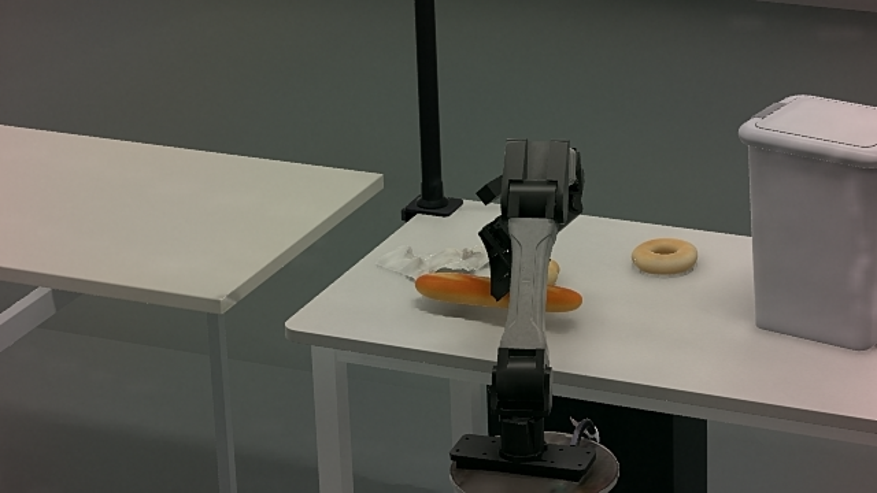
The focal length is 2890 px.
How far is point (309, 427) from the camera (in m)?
5.91
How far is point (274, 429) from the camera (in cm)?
590.6
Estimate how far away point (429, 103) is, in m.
4.87
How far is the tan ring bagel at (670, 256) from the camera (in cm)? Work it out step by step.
True size ~ 10.5 cm
Edges: (632, 256), (697, 256)
Size in pixels = 697 - 632 = 65 px
Depth = focal length * true size / size in pixels = 2890 * 10.5 / 65 = 466.8 cm
